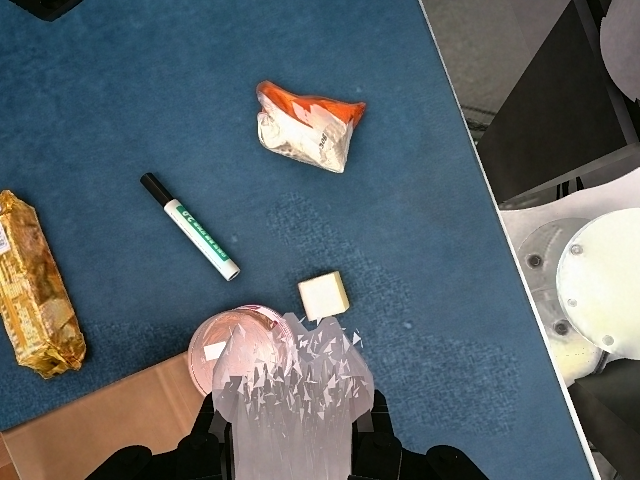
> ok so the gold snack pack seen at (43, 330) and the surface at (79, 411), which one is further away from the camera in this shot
the gold snack pack seen at (43, 330)
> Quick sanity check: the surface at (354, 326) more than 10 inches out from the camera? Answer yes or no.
yes
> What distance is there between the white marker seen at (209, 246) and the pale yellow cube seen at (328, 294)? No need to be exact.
approximately 5 inches
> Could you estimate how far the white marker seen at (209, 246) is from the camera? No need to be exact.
approximately 19 inches
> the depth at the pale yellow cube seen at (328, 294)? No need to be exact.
approximately 18 inches
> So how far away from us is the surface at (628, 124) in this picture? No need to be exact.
approximately 17 inches
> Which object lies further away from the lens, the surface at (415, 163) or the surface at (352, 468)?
the surface at (415, 163)
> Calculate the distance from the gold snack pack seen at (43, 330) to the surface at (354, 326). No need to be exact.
approximately 12 inches
